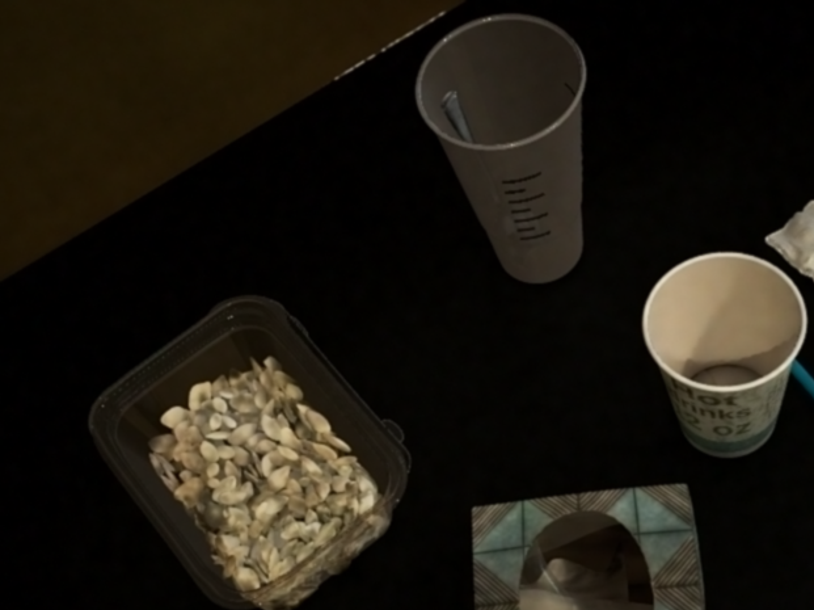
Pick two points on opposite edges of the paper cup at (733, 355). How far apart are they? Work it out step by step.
Physical size ≈ 8.5 cm
Opposite edges: (642, 325), (788, 374)
Size in pixels = √((788 − 642)² + (374 − 325)²) = 154 px
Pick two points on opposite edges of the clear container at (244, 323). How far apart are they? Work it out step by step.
Physical size ≈ 17.9 cm
Opposite edges: (171, 340), (340, 562)
Size in pixels = √((340 − 171)² + (562 − 340)²) = 279 px
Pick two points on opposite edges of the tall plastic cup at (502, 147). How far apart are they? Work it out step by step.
Physical size ≈ 8.3 cm
Opposite edges: (443, 146), (580, 149)
Size in pixels = √((580 − 443)² + (149 − 146)²) = 137 px
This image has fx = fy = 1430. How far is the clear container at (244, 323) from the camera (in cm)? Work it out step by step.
Depth = focal length × physical size / size in pixels = 1430 × 17.9 / 279 = 91.7 cm
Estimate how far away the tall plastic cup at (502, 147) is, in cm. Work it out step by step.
Depth = focal length × physical size / size in pixels = 1430 × 8.3 / 137 = 86.6 cm
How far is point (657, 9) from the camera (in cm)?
105.2
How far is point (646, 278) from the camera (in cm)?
94.2
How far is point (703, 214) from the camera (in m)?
0.959
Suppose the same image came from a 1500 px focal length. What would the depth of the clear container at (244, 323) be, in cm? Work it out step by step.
Depth = focal length × physical size / size in pixels = 1500 × 17.9 / 279 = 96.2 cm
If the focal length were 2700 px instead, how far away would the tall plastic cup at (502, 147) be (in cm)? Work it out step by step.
Depth = focal length × physical size / size in pixels = 2700 × 8.3 / 137 = 163.6 cm
